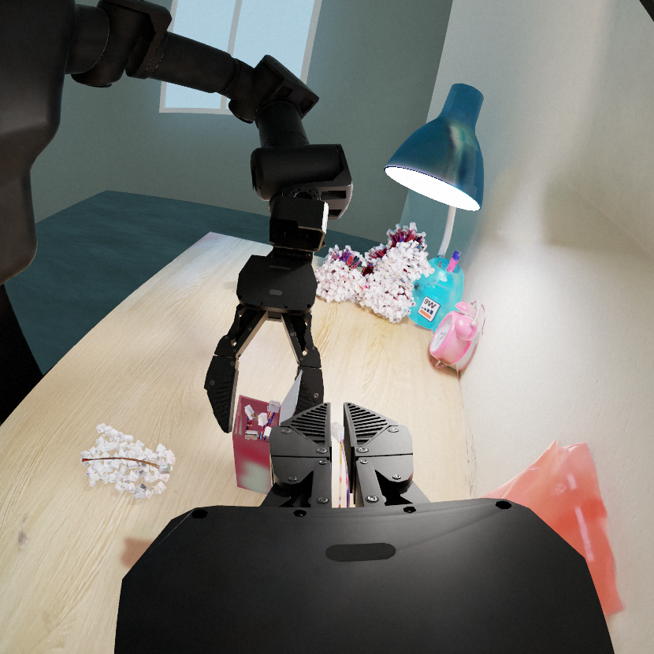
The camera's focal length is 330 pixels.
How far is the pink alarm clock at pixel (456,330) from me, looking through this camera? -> About 47.4 centimeters from the camera.
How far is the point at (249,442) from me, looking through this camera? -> About 25.6 centimeters from the camera.
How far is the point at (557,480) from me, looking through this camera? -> About 18.8 centimeters from the camera.
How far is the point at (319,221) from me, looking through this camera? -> About 26.0 centimeters from the camera.
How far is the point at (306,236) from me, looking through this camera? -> About 31.7 centimeters from the camera.
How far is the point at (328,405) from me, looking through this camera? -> About 19.4 centimeters from the camera.
